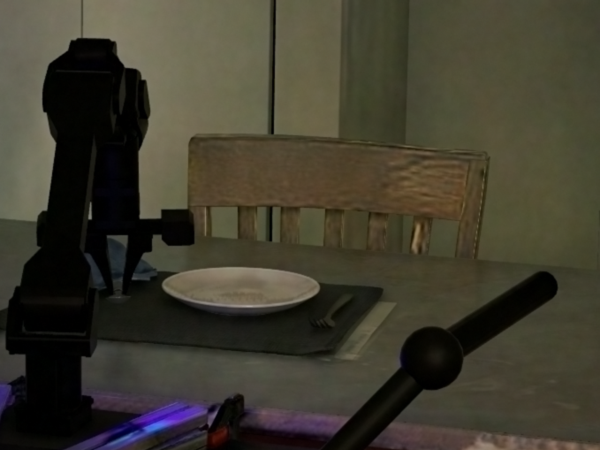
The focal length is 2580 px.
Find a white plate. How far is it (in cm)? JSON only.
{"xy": [217, 292], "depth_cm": 324.3}
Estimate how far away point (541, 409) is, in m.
2.81
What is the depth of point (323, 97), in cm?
478.9
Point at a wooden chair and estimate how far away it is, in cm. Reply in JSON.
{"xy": [337, 182], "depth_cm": 360.5}
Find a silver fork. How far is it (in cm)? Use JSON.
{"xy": [322, 323], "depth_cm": 312.8}
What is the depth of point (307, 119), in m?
4.81
